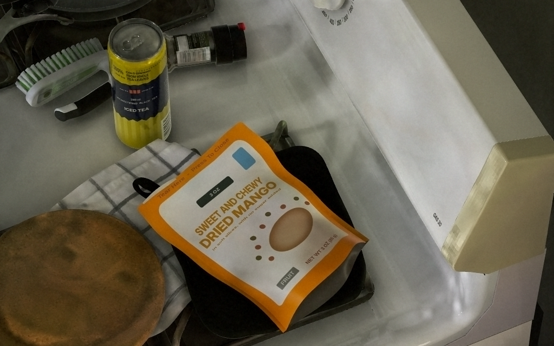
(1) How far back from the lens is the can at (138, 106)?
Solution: It's about 7 ft away.
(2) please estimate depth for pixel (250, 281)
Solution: Its depth is about 7 ft.
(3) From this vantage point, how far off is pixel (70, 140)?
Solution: The depth is 7 ft.
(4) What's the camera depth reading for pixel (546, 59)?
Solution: Depth: 7 ft.
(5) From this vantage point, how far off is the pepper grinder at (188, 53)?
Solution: About 7 ft from the camera.
